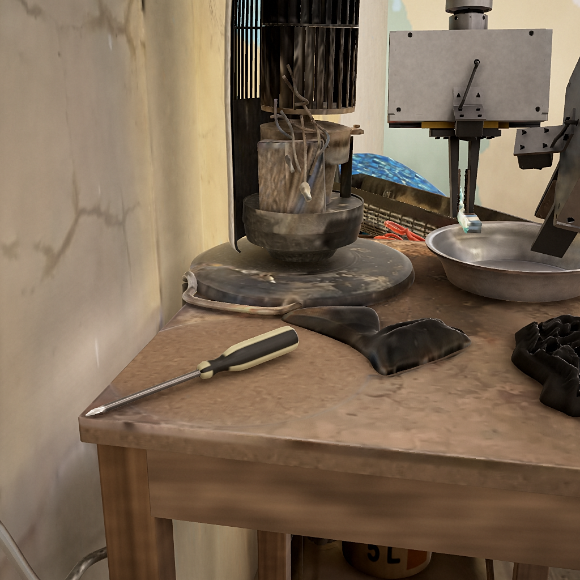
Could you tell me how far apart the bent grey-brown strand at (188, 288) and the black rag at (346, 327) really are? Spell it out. One hundred eighty-three millimetres
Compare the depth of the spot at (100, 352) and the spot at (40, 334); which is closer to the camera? The spot at (40, 334)
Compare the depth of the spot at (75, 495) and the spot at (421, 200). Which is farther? The spot at (421, 200)
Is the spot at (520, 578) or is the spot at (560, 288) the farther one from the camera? The spot at (520, 578)
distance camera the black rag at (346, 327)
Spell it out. Six hundred ninety-two millimetres
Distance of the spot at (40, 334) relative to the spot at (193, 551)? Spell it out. Five hundred forty-one millimetres
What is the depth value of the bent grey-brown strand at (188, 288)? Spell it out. Seven hundred ninety-five millimetres
